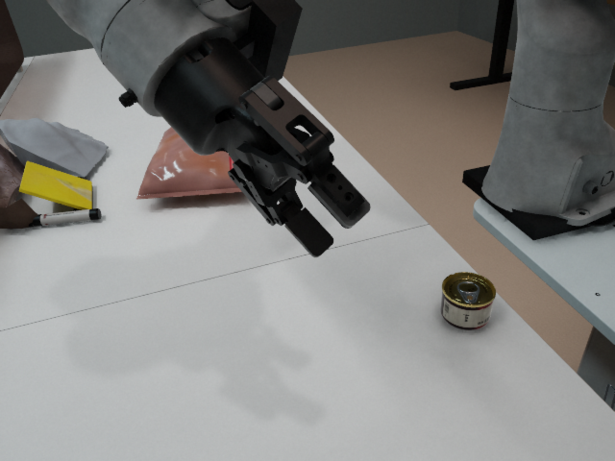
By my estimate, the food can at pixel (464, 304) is 0.489 m from the camera.
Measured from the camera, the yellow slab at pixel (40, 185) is 0.740 m away.
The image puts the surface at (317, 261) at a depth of 0.624 m.
